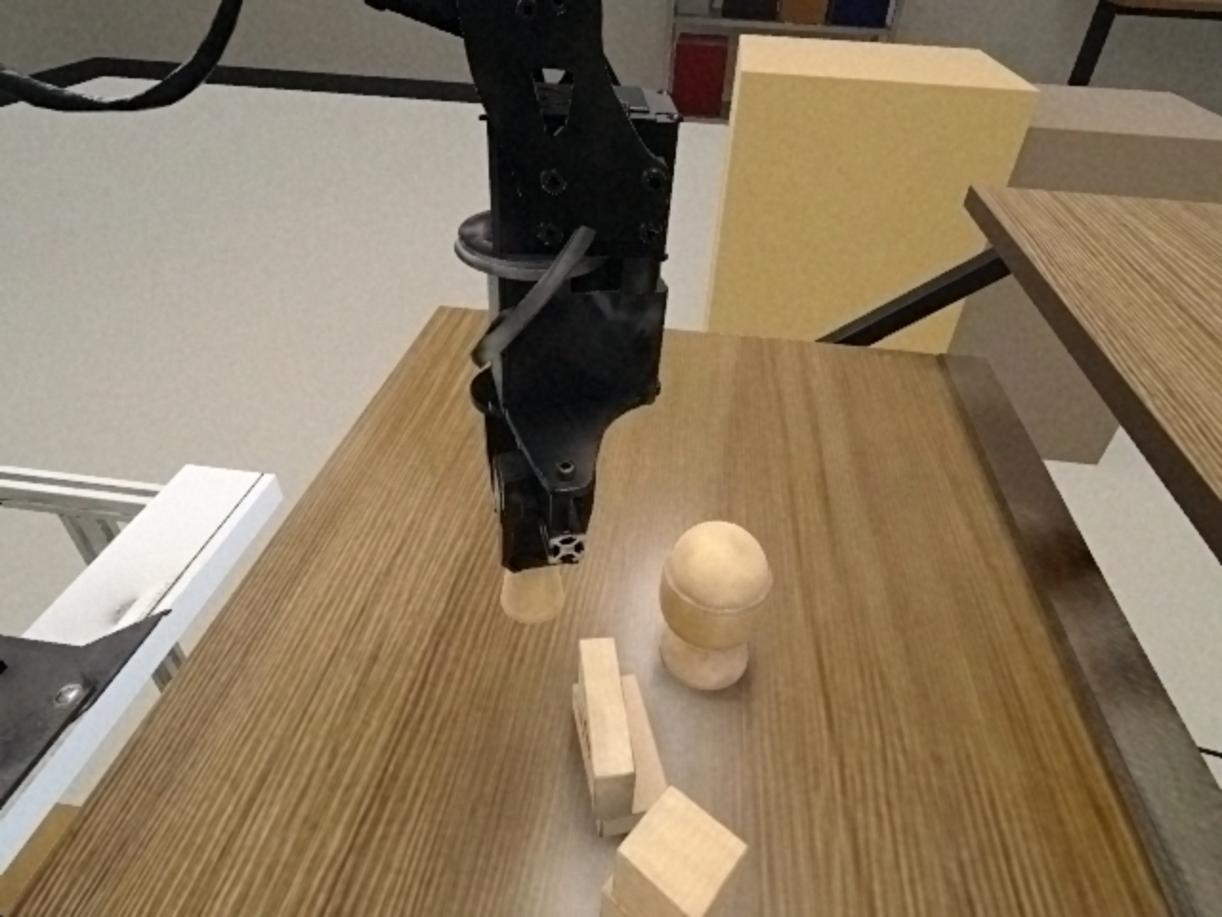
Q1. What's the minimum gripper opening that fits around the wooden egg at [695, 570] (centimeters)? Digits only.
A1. 4.0

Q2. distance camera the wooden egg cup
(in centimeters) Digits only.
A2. 33.7

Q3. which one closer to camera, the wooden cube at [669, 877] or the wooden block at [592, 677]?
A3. wooden cube

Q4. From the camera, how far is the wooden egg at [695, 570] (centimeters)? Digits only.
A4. 30.2

